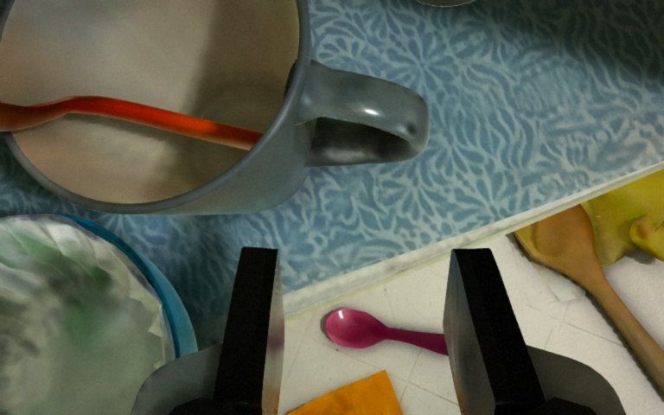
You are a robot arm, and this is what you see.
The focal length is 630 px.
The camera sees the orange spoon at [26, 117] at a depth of 16.6 cm.
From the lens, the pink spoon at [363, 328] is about 61.0 cm away.
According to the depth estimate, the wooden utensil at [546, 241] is 58.6 cm from the camera.
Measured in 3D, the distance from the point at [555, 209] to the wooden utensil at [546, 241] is 35.3 cm.
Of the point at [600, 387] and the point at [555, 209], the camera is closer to the point at [600, 387].
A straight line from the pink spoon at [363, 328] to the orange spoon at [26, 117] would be 47.9 cm long.
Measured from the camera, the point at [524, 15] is 26.4 cm away.
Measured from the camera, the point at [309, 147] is 23.1 cm away.
